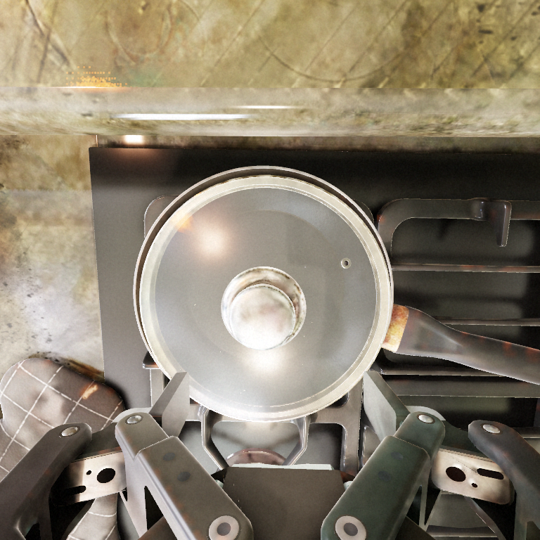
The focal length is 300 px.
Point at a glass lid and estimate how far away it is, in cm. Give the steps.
Position in the image: (214, 282)
Edges: (139, 298), (390, 298)
Span in pixels = 390 - 139 = 251 px
Actual span: about 19.1 cm
Depth = focal length * actual span / span in pixels = 300 * 19.1 / 251 = 22.8 cm
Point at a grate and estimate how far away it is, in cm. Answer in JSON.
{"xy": [522, 209], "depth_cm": 29.3}
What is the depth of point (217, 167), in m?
0.314
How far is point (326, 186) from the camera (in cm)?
22.5
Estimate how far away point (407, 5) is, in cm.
14.3
